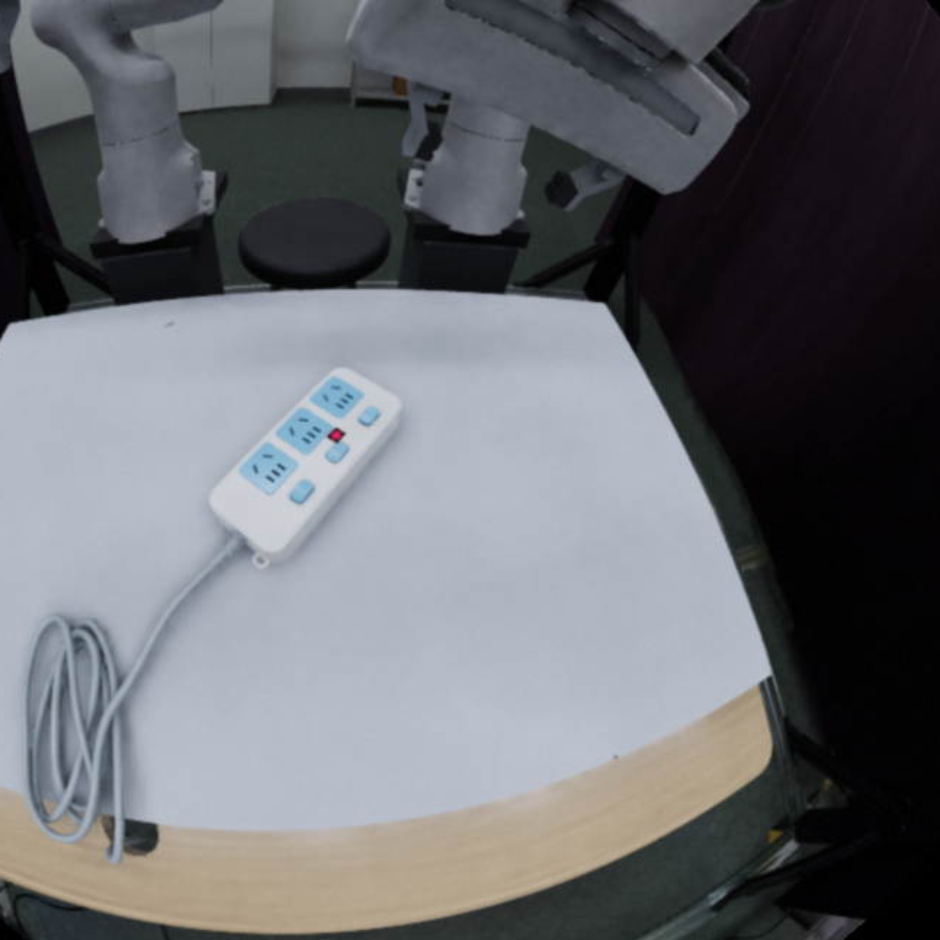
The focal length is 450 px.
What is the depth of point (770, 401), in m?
1.10
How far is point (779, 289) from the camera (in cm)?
103.0
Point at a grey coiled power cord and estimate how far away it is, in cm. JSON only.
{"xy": [63, 667], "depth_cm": 20.9}
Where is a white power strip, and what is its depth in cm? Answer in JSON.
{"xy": [308, 436], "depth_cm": 33.8}
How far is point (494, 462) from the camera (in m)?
0.39
